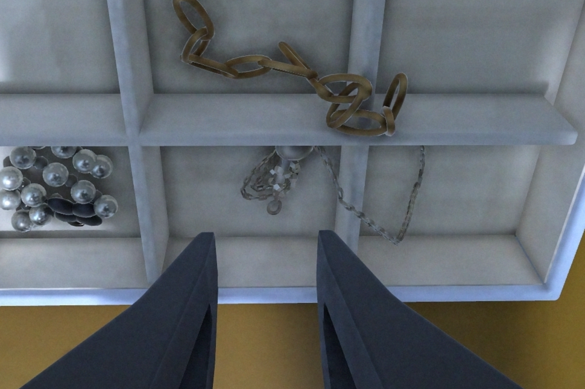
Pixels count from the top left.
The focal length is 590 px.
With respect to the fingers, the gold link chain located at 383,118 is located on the right.
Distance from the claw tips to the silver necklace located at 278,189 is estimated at 3cm.
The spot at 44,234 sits 7cm from the gripper's fingertips.
